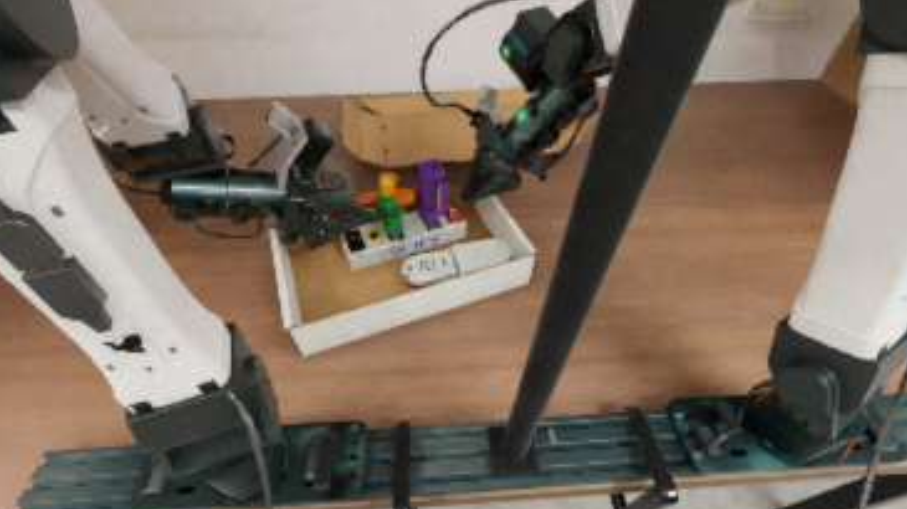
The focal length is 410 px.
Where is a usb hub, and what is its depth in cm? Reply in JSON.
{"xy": [376, 247], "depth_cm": 55.8}
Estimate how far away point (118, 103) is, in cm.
28.1
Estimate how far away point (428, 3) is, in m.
0.795
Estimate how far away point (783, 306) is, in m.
0.530
